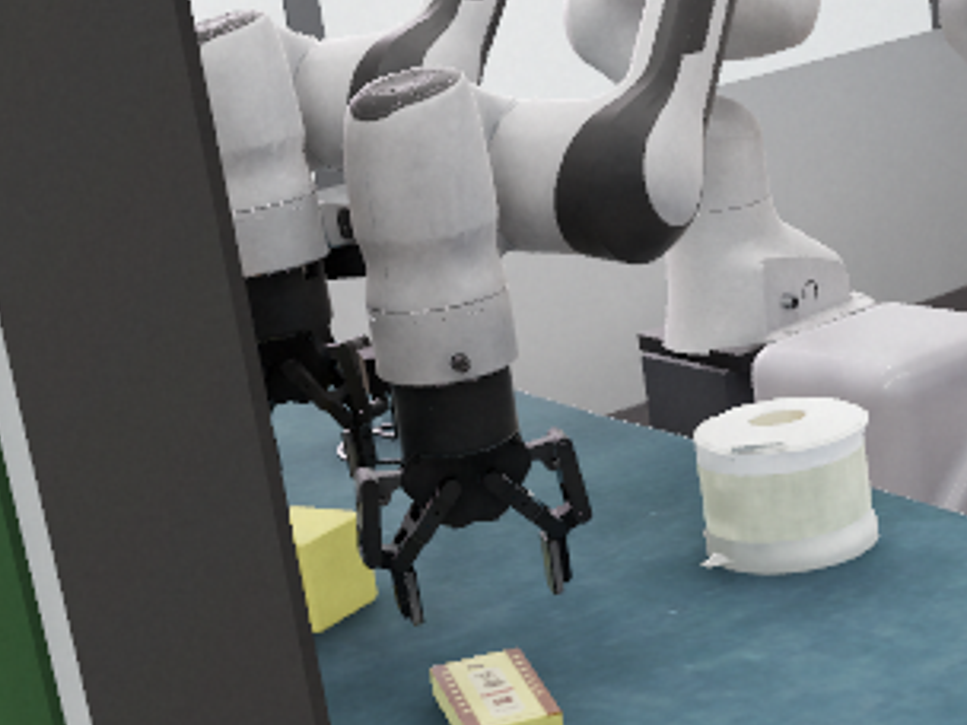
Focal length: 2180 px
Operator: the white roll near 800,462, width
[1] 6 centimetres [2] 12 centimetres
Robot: [2] 12 centimetres
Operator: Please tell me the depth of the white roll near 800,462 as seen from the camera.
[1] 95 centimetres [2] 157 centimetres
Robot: [2] 157 centimetres
